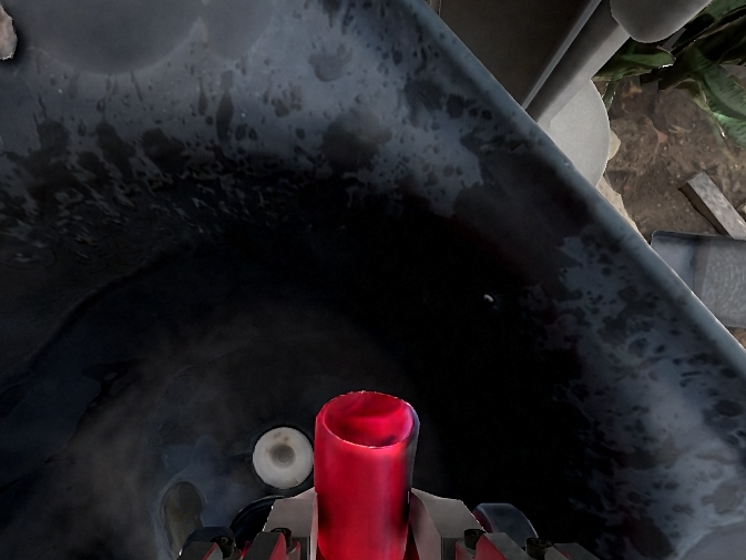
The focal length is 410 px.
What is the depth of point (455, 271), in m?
0.248
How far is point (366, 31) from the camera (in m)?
0.209
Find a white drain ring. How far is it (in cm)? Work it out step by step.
Pixel: (273, 462)
Opposite edges: (261, 436), (304, 479)
Apparent span = √((304 − 261)² + (479 − 436)²) = 61 px
Actual span ≈ 5.9 cm
Depth = focal length × actual span / apparent span = 410 × 5.9 / 61 = 39.7 cm
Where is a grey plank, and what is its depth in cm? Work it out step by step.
Pixel: (719, 216)
Opposite edges: (690, 179), (739, 239)
Apparent span = √((739 − 690)² + (239 − 179)²) = 77 px
Actual span ≈ 23.2 cm
Depth = focal length × actual span / apparent span = 410 × 23.2 / 77 = 123.5 cm
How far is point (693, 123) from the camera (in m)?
1.329
